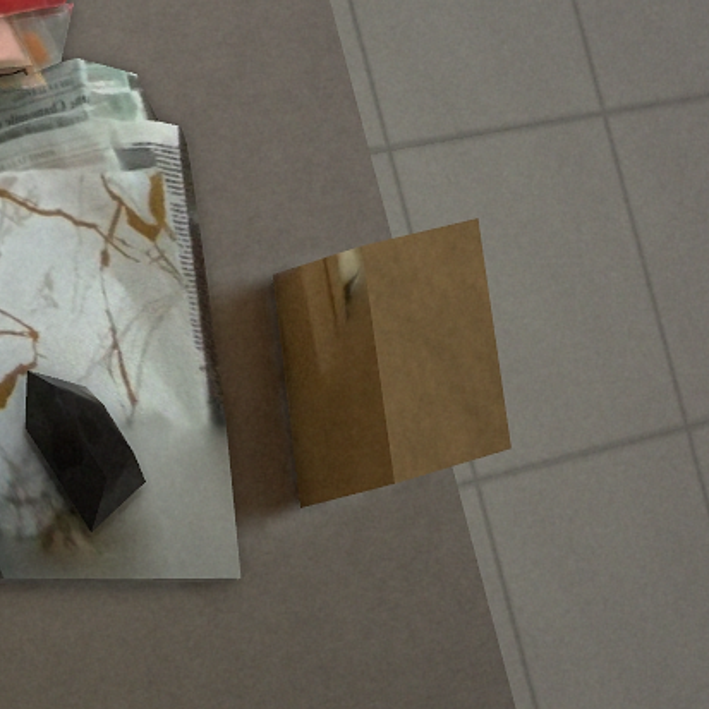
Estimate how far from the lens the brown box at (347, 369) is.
3.55m

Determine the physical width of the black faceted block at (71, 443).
0.07m

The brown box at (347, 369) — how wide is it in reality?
0.19m

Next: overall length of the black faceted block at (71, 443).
0.13m

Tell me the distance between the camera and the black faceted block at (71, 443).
3.35m

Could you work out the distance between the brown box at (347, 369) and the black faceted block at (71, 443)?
0.31m

